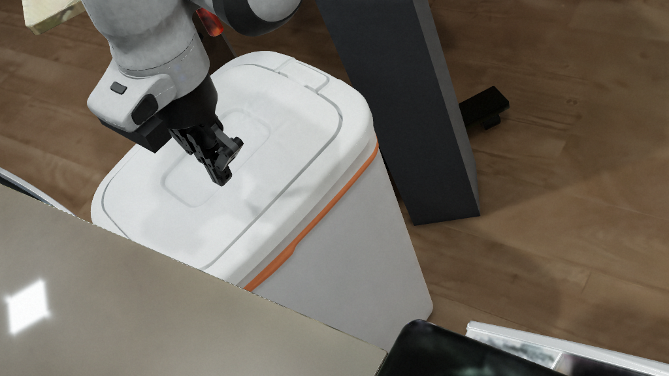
[request] Tell me the distance between the camera and the surface at (409, 2). In inches, please.
[reply] 44.6 inches
[request] Work out how far the surface at (277, 233) is from the camera's viewpoint. In inches, please.
[reply] 38.3 inches
[request] Compare the surface at (429, 316) with the surface at (178, 78): which one is closer to the camera?
[reply] The surface at (178, 78)
[request] quick q: the surface at (208, 192) farther from cam than the surface at (24, 43)?
[reply] Nope
